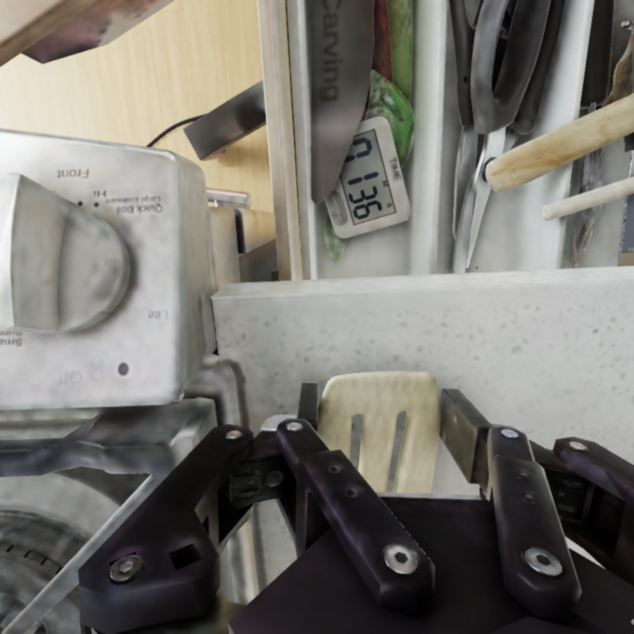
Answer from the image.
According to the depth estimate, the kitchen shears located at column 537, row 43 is 24.6 centimetres from the camera.
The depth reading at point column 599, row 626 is 6.3 centimetres.
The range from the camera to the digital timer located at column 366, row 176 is 28.6 centimetres.
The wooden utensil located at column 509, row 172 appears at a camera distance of 25.7 centimetres.
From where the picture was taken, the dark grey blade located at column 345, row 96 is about 27.2 centimetres away.
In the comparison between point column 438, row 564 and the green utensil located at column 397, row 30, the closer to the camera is point column 438, row 564.
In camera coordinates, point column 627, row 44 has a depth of 28.0 centimetres.
